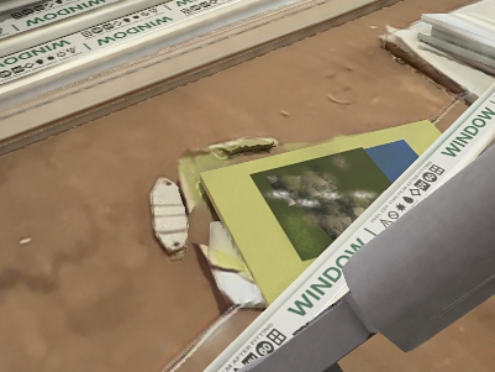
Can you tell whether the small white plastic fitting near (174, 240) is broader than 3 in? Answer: No
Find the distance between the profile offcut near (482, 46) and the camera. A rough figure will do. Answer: The distance between the lens and the profile offcut near (482, 46) is 38 in.
